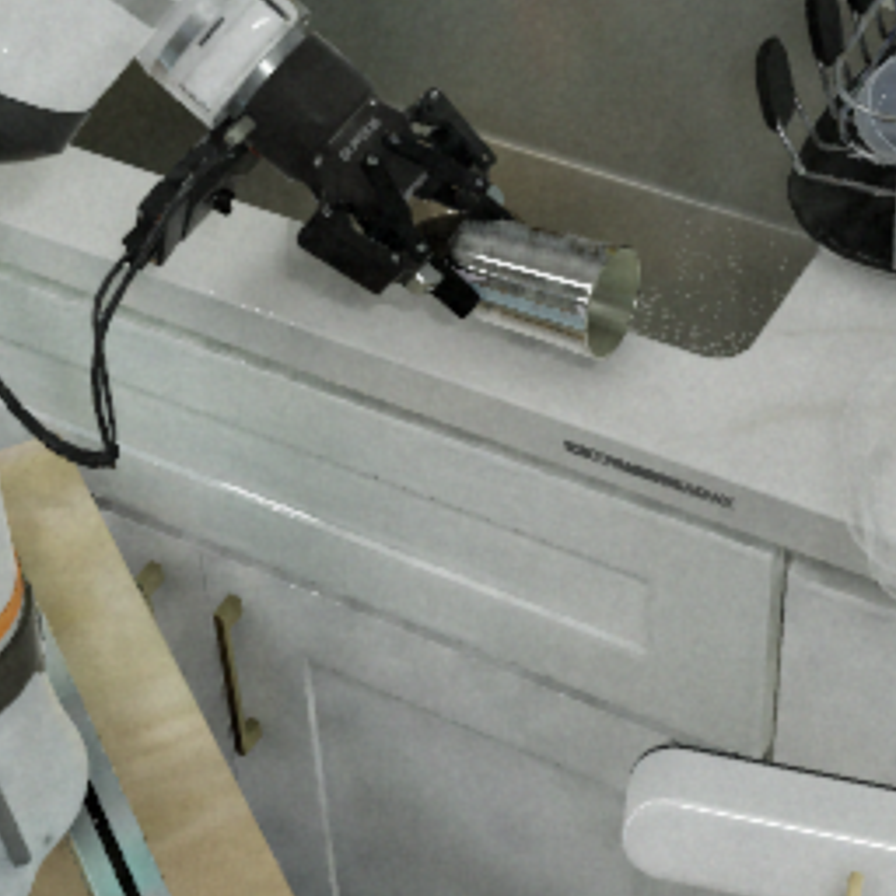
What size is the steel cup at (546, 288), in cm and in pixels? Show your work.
Physical size ≈ 10.9 cm
Endpoints: (452, 268), (636, 308)
Size in pixels = √((636 − 452)² + (308 − 268)²) = 188 px
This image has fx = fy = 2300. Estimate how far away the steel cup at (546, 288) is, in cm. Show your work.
Depth = focal length × physical size ÷ size in pixels = 2300 × 10.9 ÷ 188 = 133.4 cm
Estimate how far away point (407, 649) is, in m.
1.513
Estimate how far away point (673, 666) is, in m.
1.380
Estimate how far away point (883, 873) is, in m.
0.669
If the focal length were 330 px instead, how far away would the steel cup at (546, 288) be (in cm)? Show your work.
Depth = focal length × physical size ÷ size in pixels = 330 × 10.9 ÷ 188 = 19.1 cm
